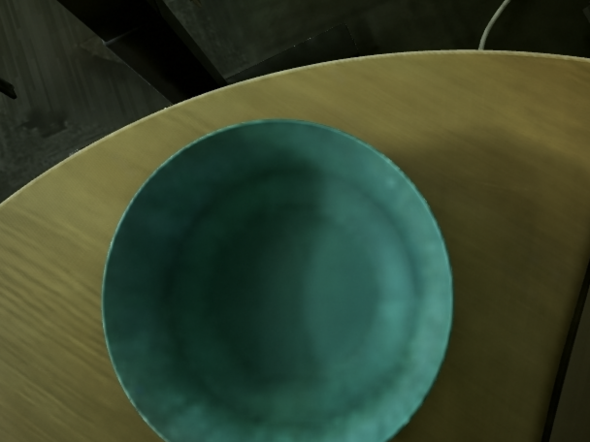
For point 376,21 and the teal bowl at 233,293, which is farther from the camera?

point 376,21

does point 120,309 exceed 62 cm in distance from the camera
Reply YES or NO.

NO

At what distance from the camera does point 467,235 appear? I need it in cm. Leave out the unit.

31.8

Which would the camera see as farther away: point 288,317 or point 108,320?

point 288,317

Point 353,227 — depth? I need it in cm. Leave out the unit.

31.9

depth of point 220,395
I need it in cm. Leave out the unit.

31.2

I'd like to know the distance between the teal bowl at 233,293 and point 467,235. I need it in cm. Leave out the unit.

13.8

